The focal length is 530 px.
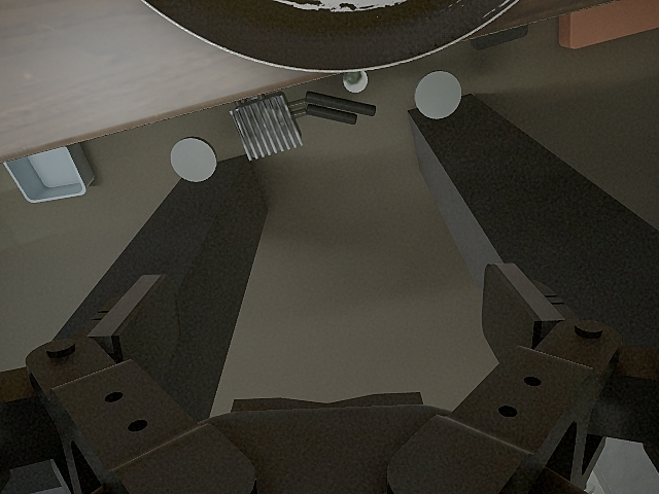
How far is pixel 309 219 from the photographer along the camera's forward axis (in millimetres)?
1242

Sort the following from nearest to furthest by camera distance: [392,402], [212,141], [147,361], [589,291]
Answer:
[392,402], [147,361], [589,291], [212,141]

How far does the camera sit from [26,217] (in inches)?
48.90

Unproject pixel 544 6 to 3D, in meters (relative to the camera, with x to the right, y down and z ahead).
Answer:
(0.104, -0.116, 0.250)

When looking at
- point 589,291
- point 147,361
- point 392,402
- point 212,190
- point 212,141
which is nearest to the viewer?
point 392,402

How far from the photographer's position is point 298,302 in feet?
4.399

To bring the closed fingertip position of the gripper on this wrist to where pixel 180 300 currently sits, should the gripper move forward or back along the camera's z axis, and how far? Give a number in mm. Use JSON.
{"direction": "forward", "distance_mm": 488}

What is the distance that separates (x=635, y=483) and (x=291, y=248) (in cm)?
101.2

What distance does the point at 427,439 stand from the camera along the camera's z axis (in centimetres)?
6.2

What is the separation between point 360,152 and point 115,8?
938 millimetres

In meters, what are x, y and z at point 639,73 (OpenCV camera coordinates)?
(0.660, -0.369, 1.091)

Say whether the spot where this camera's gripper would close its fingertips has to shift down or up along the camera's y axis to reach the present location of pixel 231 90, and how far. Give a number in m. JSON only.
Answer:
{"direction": "up", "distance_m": 0.092}

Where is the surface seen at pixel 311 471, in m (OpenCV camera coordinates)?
(-0.002, 0.030, 0.070)

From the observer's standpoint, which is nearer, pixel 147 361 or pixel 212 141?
pixel 147 361

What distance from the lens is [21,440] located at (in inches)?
3.89

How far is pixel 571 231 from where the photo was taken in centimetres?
50.8

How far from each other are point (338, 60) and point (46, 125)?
15.4 centimetres

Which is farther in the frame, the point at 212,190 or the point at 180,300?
the point at 212,190

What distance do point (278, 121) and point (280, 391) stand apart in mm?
900

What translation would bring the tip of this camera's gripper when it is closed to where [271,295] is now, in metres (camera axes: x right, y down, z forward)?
(-0.146, 0.110, 1.180)

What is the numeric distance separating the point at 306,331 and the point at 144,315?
4.180 feet

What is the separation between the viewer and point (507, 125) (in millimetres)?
854

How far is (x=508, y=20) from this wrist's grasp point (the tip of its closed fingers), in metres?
0.181

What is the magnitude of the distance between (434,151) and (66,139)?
64.0 cm

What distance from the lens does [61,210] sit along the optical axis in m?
1.234

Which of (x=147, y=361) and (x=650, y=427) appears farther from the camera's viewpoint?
(x=147, y=361)

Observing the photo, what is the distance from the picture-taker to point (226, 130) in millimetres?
1150
